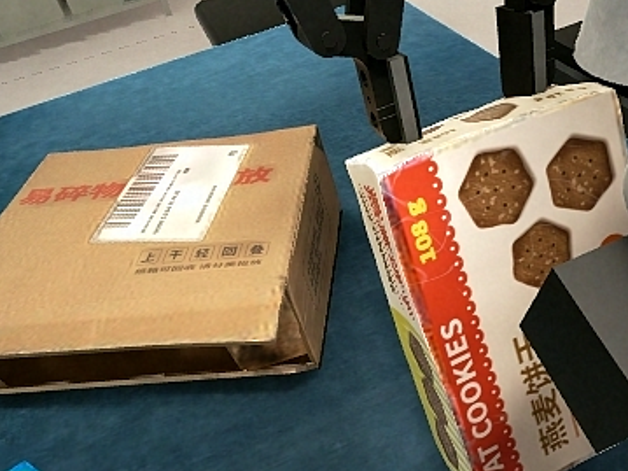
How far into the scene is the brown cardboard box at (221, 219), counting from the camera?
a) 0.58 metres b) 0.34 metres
b

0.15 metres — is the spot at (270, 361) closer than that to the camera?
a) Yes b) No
b

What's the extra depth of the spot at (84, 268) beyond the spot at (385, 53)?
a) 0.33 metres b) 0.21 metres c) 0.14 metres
c

